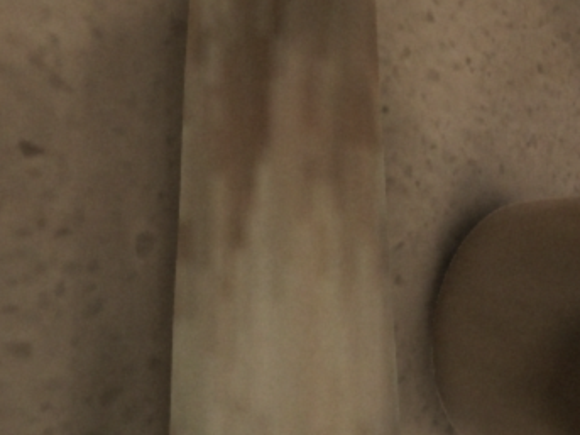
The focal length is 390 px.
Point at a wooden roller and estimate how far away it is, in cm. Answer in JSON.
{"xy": [252, 379], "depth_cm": 5.0}
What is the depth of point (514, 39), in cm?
12.7
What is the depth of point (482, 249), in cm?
10.3
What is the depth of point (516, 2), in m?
0.13
